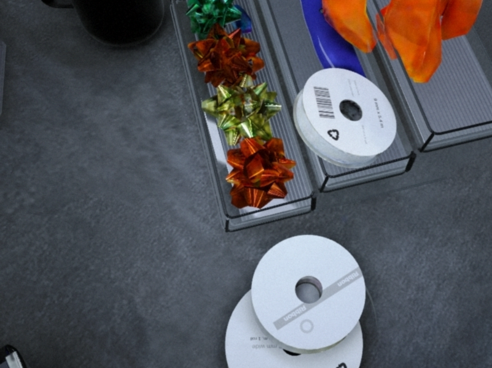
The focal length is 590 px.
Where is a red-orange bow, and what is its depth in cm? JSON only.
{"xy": [268, 171], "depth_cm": 47.1}
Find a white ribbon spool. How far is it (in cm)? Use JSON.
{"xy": [331, 91], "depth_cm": 46.0}
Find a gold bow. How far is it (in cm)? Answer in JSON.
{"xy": [239, 118], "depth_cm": 51.4}
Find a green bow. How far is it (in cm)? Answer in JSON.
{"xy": [203, 4], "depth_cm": 53.1}
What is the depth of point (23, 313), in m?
0.44
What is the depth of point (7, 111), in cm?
51.9
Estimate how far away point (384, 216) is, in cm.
50.2
